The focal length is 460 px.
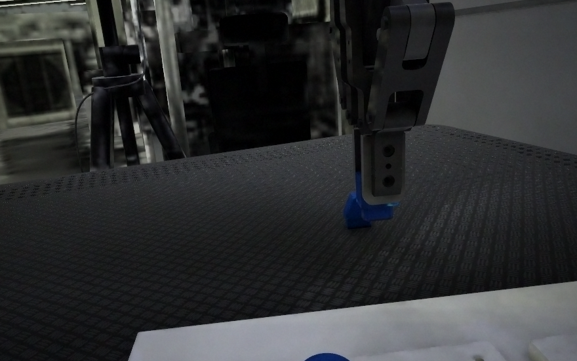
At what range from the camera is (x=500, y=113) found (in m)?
1.097

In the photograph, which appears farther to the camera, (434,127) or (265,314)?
(434,127)

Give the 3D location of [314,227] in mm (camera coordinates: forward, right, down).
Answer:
(358, 20, 37)

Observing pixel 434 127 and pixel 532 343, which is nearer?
pixel 532 343

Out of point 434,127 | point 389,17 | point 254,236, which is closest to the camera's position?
point 389,17

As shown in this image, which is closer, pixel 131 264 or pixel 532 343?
pixel 532 343

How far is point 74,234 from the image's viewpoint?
379mm

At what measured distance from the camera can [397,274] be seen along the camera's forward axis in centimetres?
28.1

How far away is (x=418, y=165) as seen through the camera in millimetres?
499

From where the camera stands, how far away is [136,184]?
1.655 feet

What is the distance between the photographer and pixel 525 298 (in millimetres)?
236

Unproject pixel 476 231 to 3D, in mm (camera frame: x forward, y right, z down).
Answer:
(331, 135, 37)

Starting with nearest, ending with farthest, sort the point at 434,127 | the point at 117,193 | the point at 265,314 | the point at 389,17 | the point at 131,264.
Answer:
the point at 389,17
the point at 265,314
the point at 131,264
the point at 117,193
the point at 434,127

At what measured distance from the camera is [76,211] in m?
0.433

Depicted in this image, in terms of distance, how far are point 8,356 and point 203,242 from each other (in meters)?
0.145

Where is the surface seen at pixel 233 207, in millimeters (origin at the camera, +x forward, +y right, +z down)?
(415, -50, 24)

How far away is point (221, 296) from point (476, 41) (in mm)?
1010

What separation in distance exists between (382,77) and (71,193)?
0.412 m

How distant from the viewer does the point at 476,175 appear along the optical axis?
45.1 cm

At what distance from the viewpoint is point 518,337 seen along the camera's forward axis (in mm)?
209

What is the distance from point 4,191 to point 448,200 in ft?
1.546

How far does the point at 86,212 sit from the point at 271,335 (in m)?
0.277

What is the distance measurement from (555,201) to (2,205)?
20.44 inches
